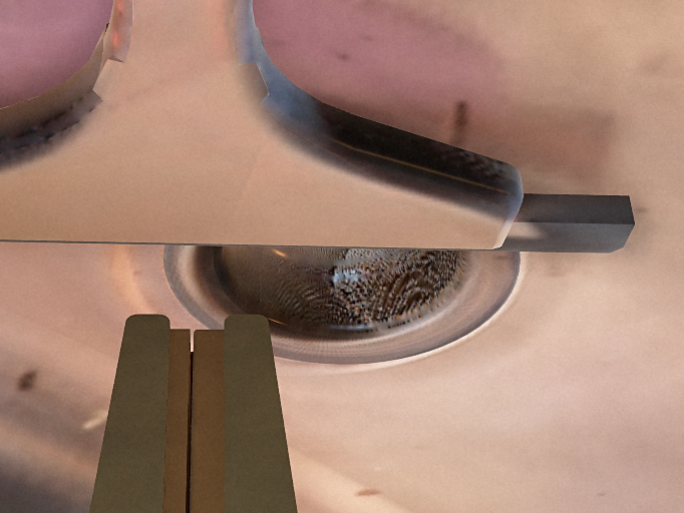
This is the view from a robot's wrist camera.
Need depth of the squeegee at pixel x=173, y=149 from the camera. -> 11.9 inches
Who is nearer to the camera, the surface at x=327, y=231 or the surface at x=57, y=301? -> the surface at x=327, y=231
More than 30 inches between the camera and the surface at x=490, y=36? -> no
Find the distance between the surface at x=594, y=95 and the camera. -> 13.2 inches
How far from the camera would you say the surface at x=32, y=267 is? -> 15.1 inches
